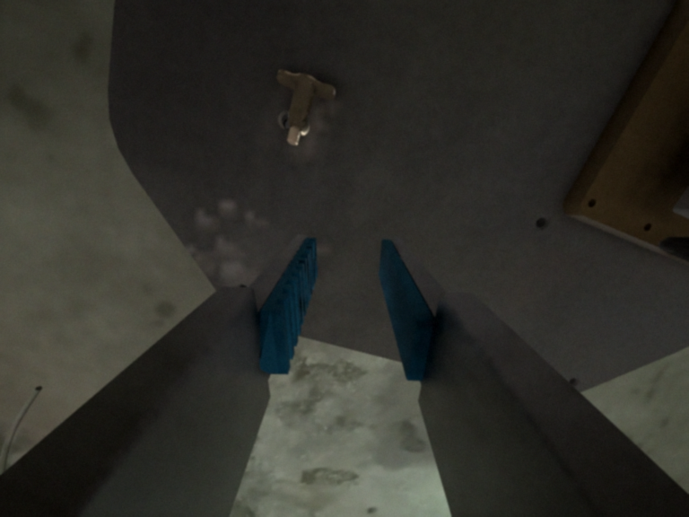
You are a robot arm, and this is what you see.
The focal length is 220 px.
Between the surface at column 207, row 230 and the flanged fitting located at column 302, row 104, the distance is 118 mm.
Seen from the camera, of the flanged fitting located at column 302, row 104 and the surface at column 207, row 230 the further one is the surface at column 207, row 230.
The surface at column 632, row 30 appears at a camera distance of 162 mm.
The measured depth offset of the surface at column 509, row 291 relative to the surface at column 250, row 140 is 48 mm.
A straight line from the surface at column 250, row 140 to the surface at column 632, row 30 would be 287 mm long.
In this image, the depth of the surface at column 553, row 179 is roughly 187 mm.
